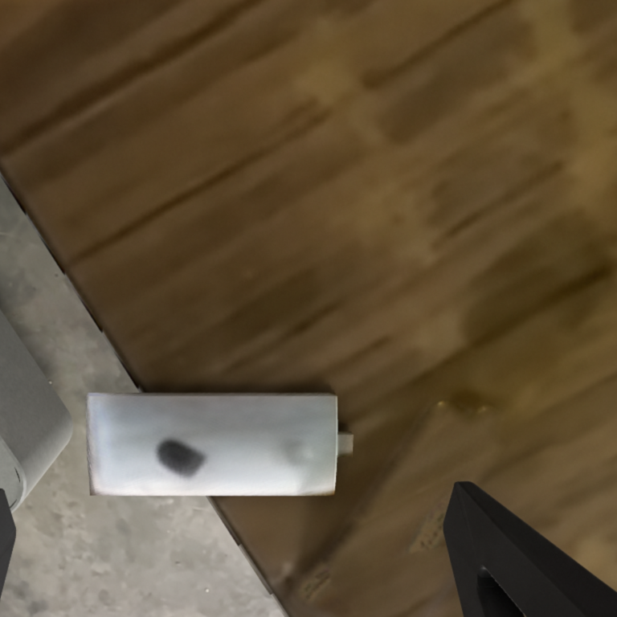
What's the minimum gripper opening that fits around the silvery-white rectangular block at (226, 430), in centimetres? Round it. 3 centimetres
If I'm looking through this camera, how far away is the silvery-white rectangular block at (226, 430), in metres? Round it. 0.13 metres
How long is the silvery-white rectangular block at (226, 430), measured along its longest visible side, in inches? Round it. 3 inches
